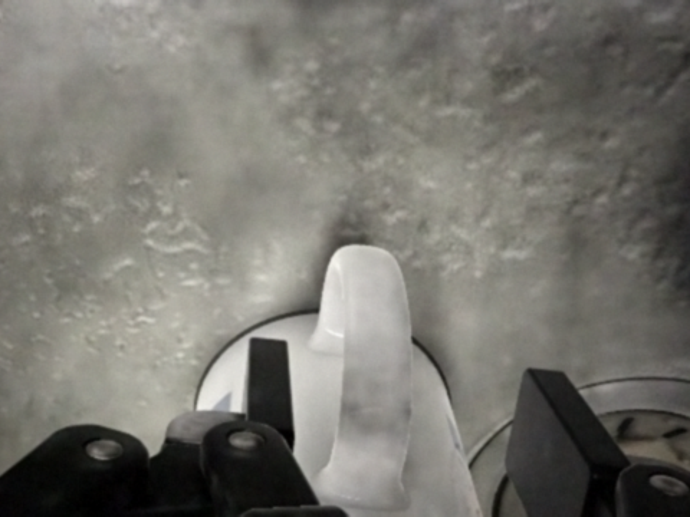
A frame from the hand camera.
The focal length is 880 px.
Getting the fingertips onto pixel column 523, row 124 requires moving 2in to the right, 2in up and 3in forward.
In the photo, pixel column 279, row 236 is found to the left of the gripper.
The gripper, to aim squarely at pixel column 361, row 279, must move in the image up.
